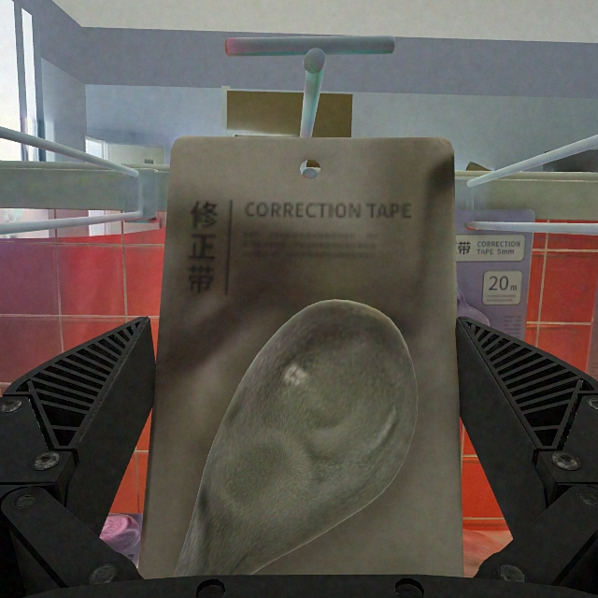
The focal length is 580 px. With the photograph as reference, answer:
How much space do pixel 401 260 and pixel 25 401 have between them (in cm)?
11.2

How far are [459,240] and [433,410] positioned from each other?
273 mm

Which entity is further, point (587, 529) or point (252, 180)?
point (252, 180)

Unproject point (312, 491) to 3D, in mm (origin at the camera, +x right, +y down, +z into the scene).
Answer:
(4, 52, 156)

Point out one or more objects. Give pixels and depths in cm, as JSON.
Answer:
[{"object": "peg hook", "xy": [134, 190], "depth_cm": 42.4}, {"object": "grey pack", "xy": [294, 265], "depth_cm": 18.3}]

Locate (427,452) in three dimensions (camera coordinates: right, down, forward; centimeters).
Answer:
(3.7, 4.5, 16.8)

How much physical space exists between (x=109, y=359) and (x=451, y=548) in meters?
0.107

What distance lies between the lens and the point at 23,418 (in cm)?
12.7

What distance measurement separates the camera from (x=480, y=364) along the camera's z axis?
15.0 centimetres

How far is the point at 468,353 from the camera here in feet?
0.528

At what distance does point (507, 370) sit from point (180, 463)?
9.8 cm

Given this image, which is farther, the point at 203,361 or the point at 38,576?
the point at 203,361

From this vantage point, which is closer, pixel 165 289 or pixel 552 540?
pixel 552 540

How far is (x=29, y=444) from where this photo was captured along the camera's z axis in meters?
0.118

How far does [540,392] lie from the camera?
0.446 ft

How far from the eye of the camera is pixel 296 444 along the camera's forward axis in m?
0.159

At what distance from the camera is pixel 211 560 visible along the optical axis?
15.4 centimetres

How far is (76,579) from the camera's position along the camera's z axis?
0.289 ft
